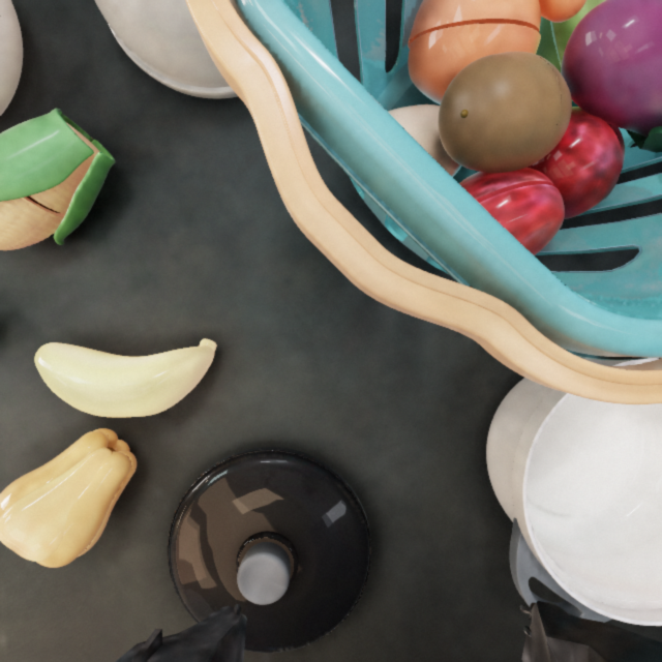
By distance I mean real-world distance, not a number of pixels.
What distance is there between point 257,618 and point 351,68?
0.310m

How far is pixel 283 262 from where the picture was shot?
0.215 m

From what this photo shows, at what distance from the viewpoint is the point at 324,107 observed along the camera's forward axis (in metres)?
0.089

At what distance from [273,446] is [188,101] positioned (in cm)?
20.5

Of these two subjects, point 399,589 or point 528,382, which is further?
point 399,589

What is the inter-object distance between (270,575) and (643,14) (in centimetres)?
28.3

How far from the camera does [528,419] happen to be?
173mm

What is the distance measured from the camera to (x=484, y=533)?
0.217 metres

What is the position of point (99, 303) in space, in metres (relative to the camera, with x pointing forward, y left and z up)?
(0.215, 0.134, 0.016)

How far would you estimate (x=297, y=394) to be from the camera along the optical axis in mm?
216

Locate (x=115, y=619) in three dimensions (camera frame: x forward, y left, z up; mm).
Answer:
(217, 126, -168)

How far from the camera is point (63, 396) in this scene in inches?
7.25

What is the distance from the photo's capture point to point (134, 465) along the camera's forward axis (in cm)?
20.1

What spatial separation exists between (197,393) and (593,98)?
0.780ft

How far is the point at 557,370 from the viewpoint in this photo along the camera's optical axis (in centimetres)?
9.2
